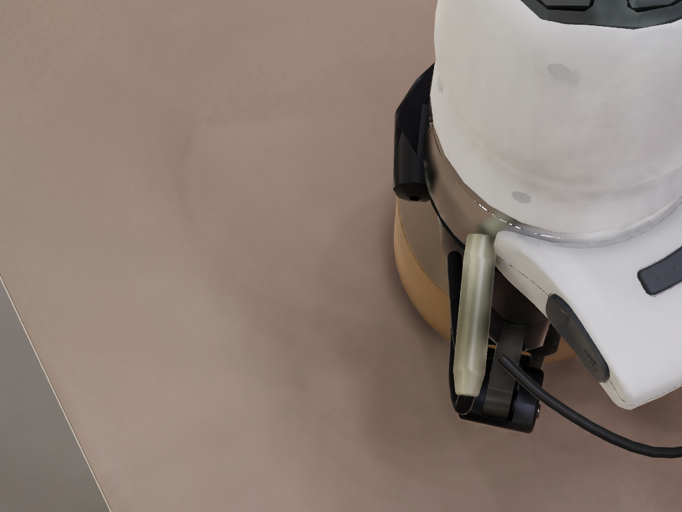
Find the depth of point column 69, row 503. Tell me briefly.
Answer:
About 71 inches from the camera.
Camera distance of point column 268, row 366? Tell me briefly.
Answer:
Around 36 inches.
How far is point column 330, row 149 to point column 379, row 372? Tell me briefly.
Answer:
Around 4 inches, point to point.
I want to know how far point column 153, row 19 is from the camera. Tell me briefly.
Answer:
Close to 38 inches.
